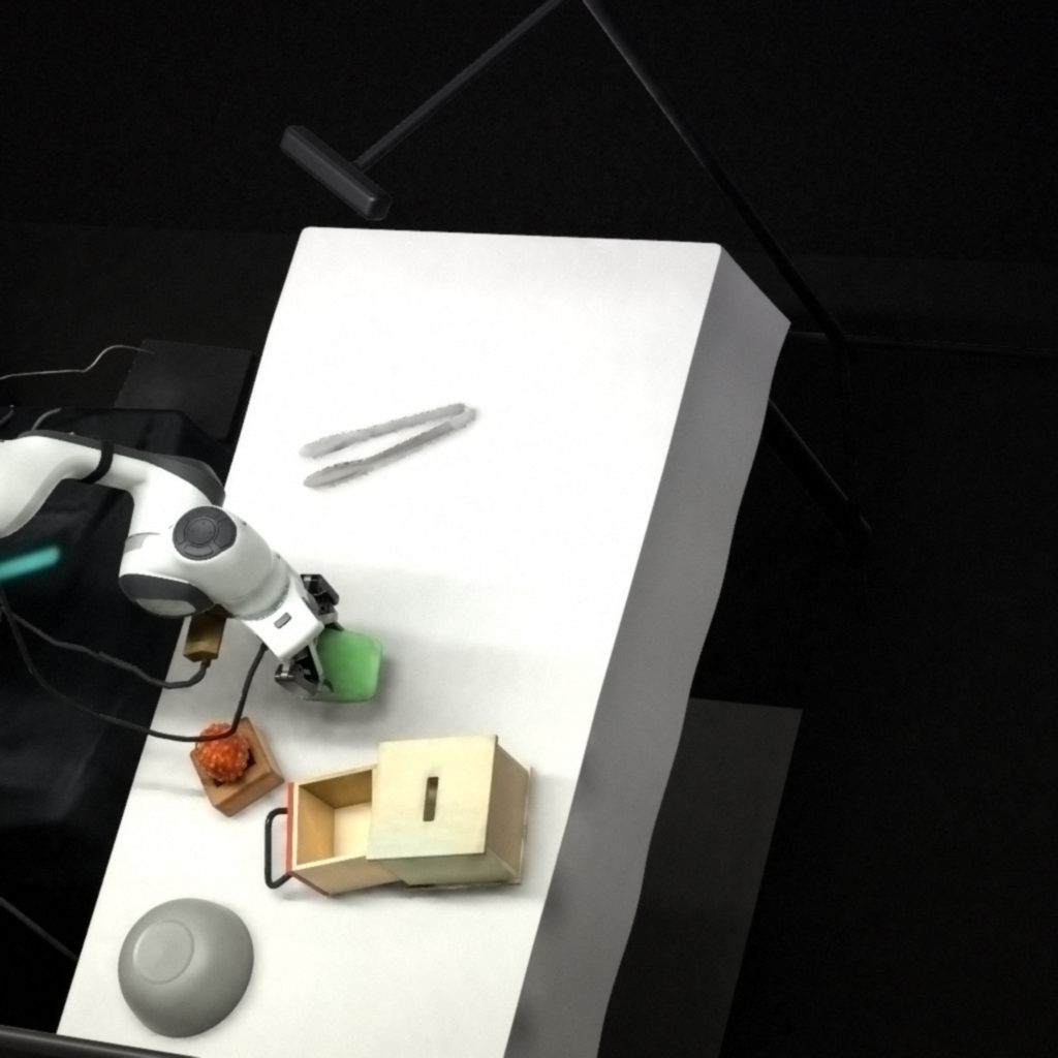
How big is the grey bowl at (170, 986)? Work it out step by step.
Physical size ≈ 16.8 cm
Edges: (135, 1015), (236, 914)
Apparent size = √((236 - 135)² + (1015 - 914)²) = 143 px
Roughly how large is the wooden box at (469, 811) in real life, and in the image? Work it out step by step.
Physical size ≈ 18.8 cm
Edges: (370, 816), (529, 808)
Apparent size = √((529 - 370)² + (816 - 808)²) = 159 px
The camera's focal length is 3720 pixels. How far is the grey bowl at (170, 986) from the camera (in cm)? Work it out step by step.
Depth = focal length · physical size / apparent size = 3720 · 16.8 / 143 = 437.0 cm
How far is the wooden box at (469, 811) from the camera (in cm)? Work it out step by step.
Depth = focal length · physical size / apparent size = 3720 · 18.8 / 159 = 439.8 cm
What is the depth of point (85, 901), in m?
4.779
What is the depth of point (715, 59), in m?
5.633
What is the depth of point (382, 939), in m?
4.346
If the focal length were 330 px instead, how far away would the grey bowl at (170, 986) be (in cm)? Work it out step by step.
Depth = focal length · physical size / apparent size = 330 · 16.8 / 143 = 38.8 cm
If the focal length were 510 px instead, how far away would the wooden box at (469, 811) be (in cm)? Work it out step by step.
Depth = focal length · physical size / apparent size = 510 · 18.8 / 159 = 60.3 cm
